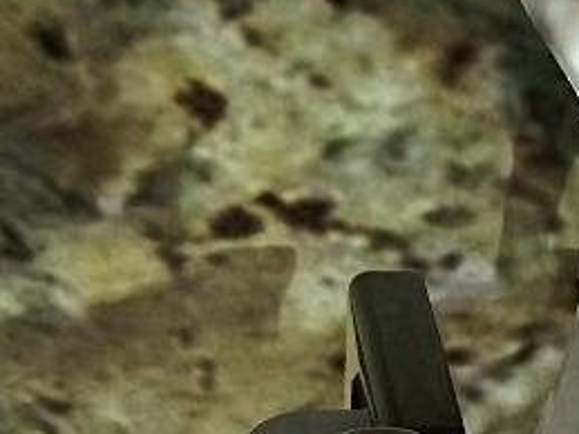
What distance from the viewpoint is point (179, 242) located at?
7.41 inches

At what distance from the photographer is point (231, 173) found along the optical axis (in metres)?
0.181

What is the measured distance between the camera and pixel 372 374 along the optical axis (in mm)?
145

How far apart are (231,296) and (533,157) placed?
0.133ft

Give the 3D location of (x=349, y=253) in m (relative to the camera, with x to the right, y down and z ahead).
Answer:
(0.007, 0.004, 0.190)

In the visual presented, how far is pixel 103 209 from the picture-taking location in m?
0.185

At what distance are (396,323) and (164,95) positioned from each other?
4.0 centimetres

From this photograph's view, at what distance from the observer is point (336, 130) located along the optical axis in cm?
17.7

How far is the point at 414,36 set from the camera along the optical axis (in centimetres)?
16.9

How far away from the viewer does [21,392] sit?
20.5 cm

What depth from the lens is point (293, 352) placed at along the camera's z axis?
0.659ft

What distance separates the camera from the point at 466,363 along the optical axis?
20.3 centimetres

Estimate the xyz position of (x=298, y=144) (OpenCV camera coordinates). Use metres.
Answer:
(0.001, -0.008, 0.178)

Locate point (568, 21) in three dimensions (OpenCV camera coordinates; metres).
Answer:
(0.028, -0.020, 0.162)
